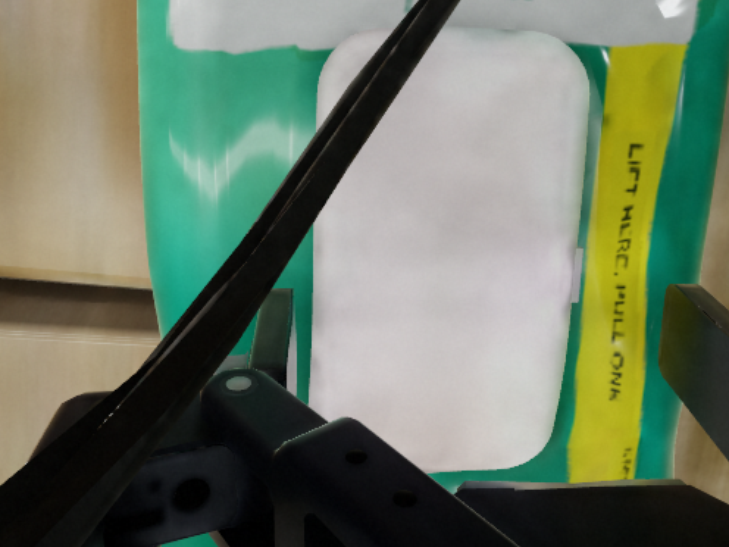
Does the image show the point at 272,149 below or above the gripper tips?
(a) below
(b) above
(b) above
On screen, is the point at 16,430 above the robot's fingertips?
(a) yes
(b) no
(b) no
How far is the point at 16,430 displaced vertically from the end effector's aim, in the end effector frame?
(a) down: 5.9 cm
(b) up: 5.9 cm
(a) down: 5.9 cm
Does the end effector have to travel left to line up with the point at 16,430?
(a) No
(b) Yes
(b) Yes
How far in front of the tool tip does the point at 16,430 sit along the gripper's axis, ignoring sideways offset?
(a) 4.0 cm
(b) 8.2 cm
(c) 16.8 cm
(a) 4.0 cm
